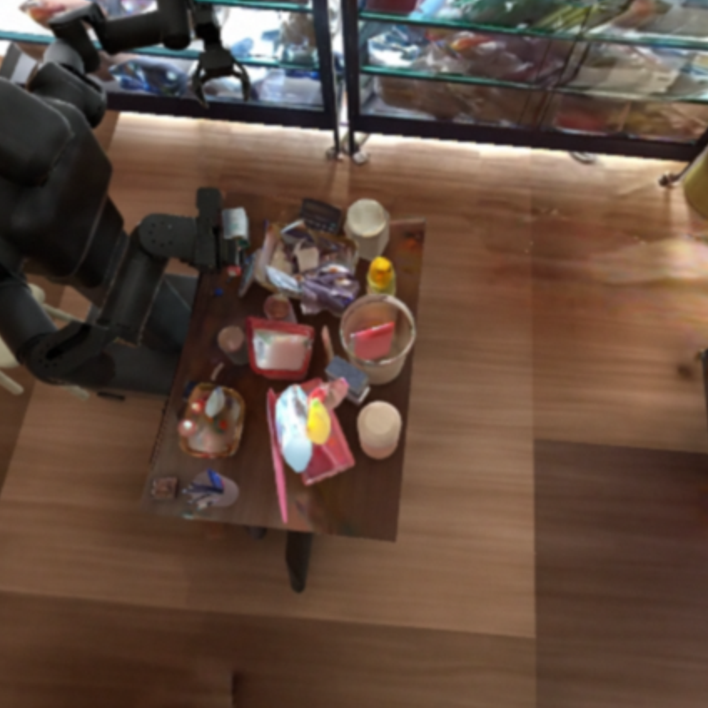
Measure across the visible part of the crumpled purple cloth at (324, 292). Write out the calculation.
Actual size ≈ 15.1 cm
Edge pixels: (300, 302), (357, 279)
Apparent size = √((357 − 300)² + (302 − 279)²) = 61 px
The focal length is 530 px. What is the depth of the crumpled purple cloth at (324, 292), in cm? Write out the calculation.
Distance from the camera = focal length × actual size / apparent size = 530 × 15.1 / 61 = 131.2 cm
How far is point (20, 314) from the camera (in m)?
0.94
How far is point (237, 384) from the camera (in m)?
1.35
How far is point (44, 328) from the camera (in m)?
0.94
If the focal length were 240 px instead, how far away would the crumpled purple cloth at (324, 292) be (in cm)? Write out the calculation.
Distance from the camera = focal length × actual size / apparent size = 240 × 15.1 / 61 = 59.4 cm
